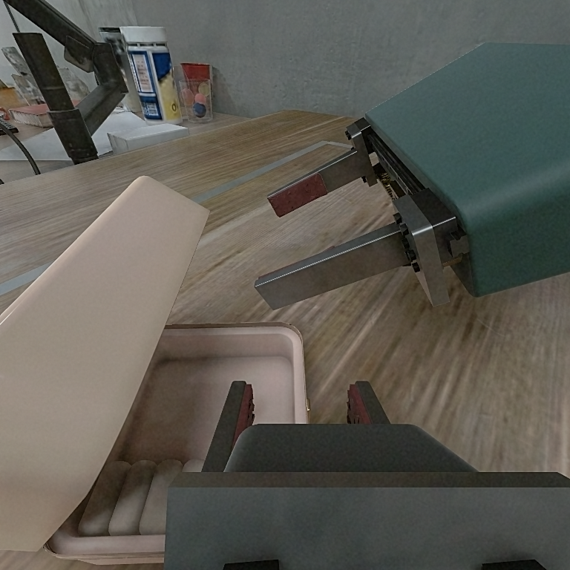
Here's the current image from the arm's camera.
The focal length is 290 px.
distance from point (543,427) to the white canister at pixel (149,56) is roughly 98.5 centimetres
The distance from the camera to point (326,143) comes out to 53.5 centimetres.
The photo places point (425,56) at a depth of 57.0 centimetres.
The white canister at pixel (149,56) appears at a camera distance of 72.3 centimetres.
